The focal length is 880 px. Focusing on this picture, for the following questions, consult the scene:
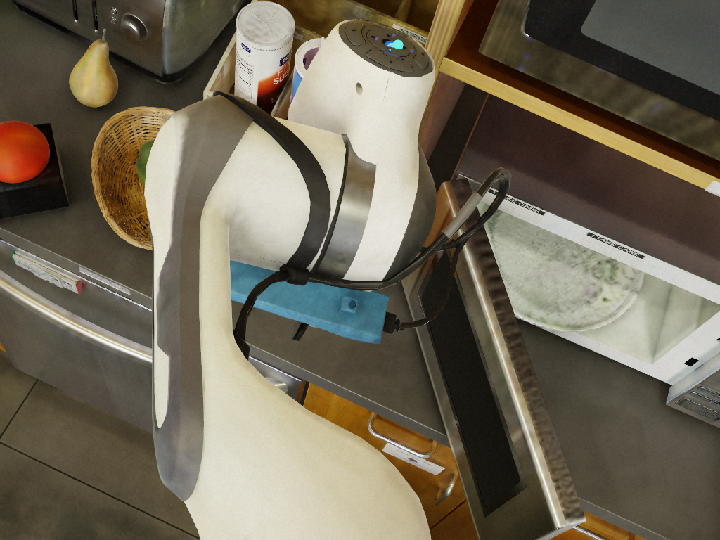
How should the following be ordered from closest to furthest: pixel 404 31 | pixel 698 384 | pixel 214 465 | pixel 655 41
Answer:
pixel 214 465 < pixel 655 41 < pixel 698 384 < pixel 404 31

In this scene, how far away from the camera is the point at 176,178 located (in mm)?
511

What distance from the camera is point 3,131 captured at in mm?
1116

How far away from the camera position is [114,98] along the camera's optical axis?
4.274ft

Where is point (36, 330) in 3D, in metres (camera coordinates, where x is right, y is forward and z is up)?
(-0.564, 1.534, -0.106)

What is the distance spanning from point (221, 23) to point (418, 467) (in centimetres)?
75.5

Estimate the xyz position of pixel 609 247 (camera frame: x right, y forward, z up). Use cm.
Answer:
(28.4, 100.3, 2.5)

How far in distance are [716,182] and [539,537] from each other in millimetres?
391

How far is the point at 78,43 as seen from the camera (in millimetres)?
1336

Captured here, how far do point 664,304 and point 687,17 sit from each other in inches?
26.74

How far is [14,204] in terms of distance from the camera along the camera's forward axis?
1163mm

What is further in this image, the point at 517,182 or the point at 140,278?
the point at 140,278

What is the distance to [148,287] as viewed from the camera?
1180mm

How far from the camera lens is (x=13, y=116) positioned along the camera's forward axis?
4.147ft

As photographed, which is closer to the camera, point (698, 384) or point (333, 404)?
point (698, 384)

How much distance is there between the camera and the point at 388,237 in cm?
54.5

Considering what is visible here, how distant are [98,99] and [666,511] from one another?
37.69 inches
